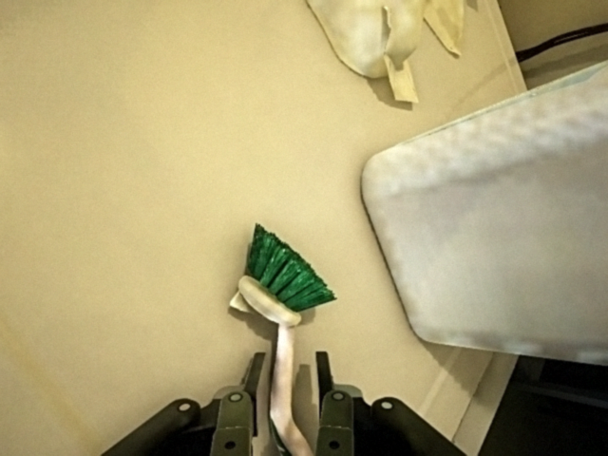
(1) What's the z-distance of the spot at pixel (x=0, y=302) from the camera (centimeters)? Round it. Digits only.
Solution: 13
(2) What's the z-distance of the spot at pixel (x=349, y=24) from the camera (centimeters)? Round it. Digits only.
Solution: 25
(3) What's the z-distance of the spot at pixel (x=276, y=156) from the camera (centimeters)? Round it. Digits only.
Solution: 22
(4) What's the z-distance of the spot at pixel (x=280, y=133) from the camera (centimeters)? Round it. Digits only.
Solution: 22
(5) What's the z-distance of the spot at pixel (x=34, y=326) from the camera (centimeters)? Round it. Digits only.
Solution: 13
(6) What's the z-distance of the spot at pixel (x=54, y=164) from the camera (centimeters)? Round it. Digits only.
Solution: 14
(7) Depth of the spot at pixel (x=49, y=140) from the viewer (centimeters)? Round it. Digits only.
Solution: 14
